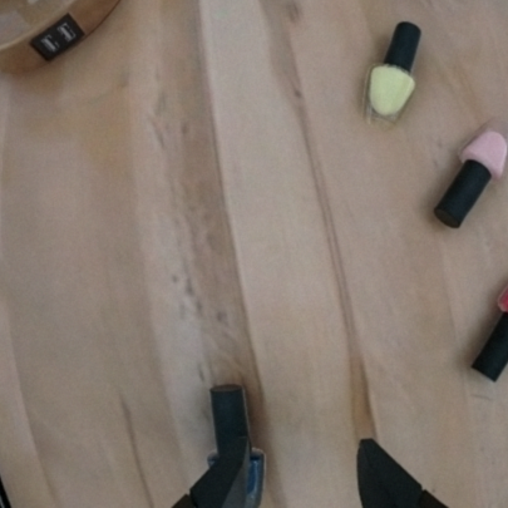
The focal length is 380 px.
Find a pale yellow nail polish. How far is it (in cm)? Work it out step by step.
Pixel: (389, 85)
Edges: (363, 92), (411, 103)
Size in the image = sqrt((411 - 363)^2 + (103 - 92)^2) = 49 px
True size ≈ 2.4 cm
Depth = focal length * true size / size in the image = 380 * 2.4 / 49 = 18.6 cm
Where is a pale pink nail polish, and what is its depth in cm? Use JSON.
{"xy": [491, 137], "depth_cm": 16.4}
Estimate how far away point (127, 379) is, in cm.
16.1
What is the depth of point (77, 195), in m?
0.182
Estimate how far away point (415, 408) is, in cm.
15.5
